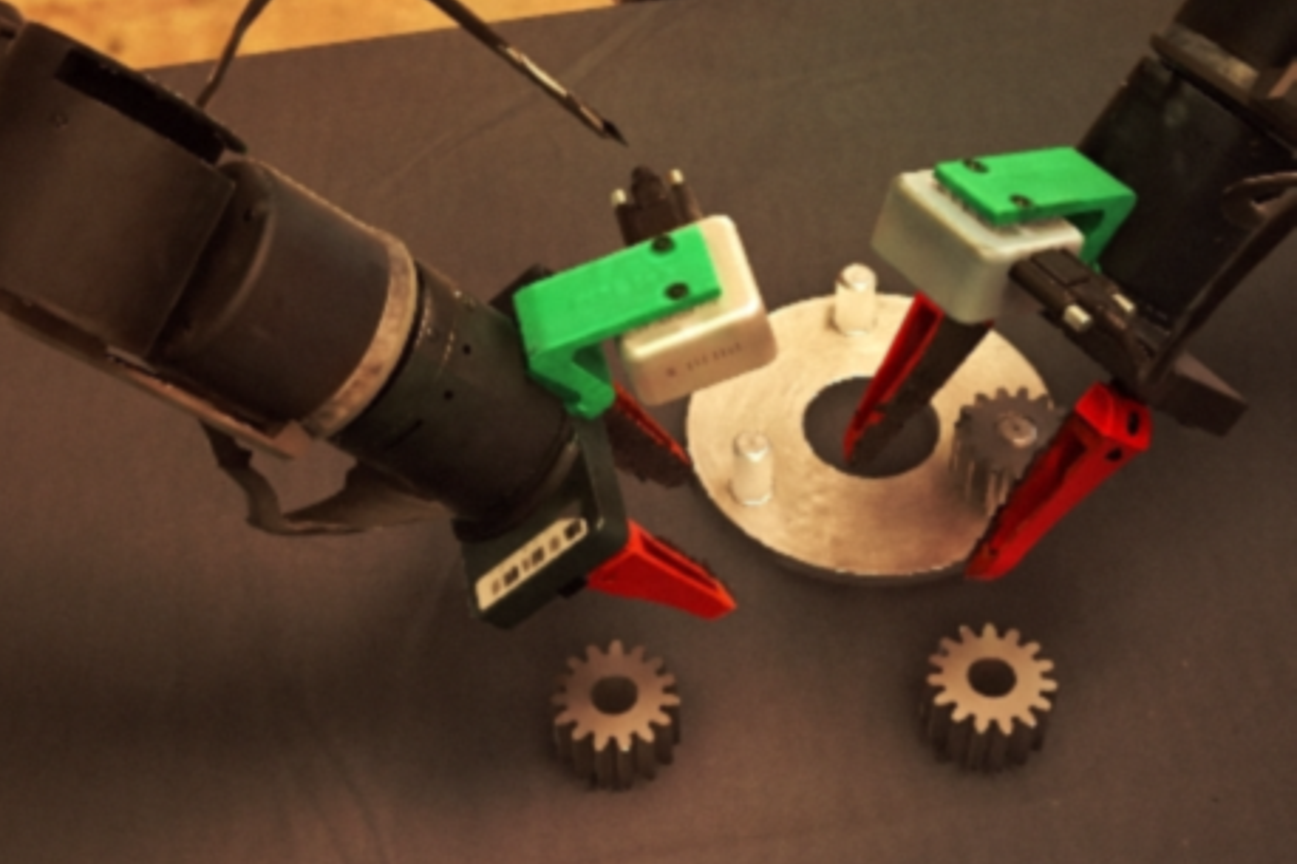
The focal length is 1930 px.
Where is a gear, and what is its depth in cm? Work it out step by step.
Pixel: (981, 703)
Opposite edges: (971, 770), (1000, 640)
Size in the image = sqrt((1000 - 971)^2 + (770 - 640)^2) = 133 px
True size: about 4.3 cm
Distance from the camera = focal length * true size / size in the image = 1930 * 4.3 / 133 = 62.4 cm
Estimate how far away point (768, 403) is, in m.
0.73
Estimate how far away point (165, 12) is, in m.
2.40
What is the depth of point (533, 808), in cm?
63.3
